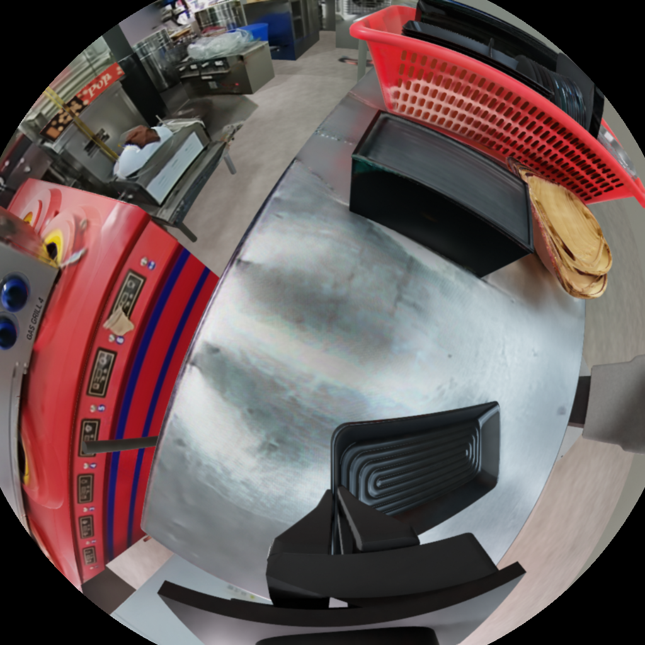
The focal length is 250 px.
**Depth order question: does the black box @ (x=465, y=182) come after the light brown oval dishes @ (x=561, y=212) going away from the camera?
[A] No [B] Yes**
A

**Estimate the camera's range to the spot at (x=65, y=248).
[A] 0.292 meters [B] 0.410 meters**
A

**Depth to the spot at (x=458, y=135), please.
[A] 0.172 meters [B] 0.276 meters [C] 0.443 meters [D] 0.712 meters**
B

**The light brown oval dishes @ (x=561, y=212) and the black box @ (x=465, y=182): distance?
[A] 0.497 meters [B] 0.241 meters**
B

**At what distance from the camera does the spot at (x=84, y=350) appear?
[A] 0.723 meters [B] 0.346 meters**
B

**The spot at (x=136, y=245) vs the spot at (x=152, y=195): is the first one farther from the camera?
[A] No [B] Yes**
A

